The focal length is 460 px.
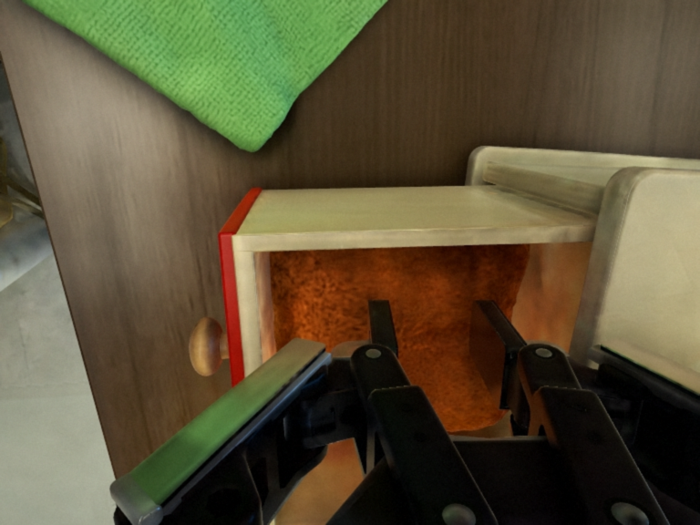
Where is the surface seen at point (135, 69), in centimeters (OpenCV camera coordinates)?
(-8.4, -7.5, 18.0)

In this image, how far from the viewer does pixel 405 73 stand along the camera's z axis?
8.24 inches

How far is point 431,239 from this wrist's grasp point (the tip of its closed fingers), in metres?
0.045

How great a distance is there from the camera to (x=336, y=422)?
118mm

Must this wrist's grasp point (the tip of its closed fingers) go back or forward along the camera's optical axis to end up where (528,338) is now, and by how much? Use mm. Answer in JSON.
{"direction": "forward", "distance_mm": 37}

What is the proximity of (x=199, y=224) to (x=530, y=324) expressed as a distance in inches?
6.18

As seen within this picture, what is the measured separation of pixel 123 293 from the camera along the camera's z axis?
21.8cm

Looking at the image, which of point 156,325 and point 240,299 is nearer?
point 240,299

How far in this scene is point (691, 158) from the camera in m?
0.249

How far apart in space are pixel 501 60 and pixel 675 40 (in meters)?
0.092

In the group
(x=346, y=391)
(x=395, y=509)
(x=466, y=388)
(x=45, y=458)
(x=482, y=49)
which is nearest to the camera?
(x=395, y=509)

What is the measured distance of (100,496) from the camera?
1060mm

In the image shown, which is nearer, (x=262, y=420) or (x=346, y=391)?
(x=262, y=420)

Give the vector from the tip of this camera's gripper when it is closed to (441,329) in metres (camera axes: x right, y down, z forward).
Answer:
(0.007, 0.004, 0.013)

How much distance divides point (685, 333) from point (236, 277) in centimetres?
13.7

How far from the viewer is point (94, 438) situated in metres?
1.010

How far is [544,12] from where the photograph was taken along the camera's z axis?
0.212m

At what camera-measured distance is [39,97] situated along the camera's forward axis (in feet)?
0.614

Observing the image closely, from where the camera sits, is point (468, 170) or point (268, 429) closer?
point (268, 429)

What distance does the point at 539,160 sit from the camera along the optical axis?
22.4 centimetres

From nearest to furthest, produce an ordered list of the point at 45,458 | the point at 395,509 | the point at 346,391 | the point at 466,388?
the point at 395,509
the point at 346,391
the point at 466,388
the point at 45,458

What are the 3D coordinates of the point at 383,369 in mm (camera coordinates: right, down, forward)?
(8, 27, 115)

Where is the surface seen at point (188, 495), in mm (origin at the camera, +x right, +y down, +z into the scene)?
(-27, 39, 77)

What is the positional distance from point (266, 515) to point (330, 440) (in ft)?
0.079

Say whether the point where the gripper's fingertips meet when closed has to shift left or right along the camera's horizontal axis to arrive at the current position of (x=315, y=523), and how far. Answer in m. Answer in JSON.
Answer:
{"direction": "left", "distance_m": 0.041}

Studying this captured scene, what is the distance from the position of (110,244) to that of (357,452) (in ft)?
0.505

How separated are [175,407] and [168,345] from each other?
3.6 cm
